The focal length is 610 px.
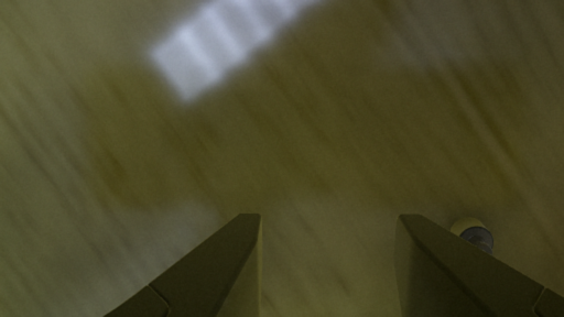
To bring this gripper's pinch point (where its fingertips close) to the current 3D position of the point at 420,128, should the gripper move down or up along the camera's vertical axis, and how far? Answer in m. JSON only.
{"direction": "up", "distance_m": 0.022}

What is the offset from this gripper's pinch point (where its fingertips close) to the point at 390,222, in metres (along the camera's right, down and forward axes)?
(0.018, 0.001, 0.038)

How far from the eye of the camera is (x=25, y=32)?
14.0cm

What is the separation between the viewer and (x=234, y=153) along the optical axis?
14.7 centimetres

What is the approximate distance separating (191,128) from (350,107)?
3.8cm

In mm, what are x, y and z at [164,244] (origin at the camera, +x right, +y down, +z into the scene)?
(-29, 22, 152)

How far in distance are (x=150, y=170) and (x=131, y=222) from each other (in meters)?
0.015

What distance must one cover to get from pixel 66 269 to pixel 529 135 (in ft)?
0.388

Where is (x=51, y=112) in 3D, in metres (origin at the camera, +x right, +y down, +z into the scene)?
(-0.055, -0.011, 0.145)

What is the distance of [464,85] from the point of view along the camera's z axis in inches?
5.60

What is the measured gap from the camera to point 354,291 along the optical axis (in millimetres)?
155

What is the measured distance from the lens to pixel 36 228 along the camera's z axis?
0.497 feet

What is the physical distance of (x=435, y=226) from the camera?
0.101 metres

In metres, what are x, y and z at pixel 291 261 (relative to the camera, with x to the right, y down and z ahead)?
(0.002, 0.026, 0.153)

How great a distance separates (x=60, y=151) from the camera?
147 millimetres

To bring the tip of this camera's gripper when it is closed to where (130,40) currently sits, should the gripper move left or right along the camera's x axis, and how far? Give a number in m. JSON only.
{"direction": "left", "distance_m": 0.043}

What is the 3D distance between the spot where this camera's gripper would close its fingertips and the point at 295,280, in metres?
0.045

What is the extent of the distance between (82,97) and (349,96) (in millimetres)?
63

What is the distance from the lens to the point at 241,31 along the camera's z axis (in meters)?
0.140

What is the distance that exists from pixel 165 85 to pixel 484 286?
91 mm

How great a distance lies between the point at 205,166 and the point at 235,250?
60 mm

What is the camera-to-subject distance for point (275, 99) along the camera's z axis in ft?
0.471
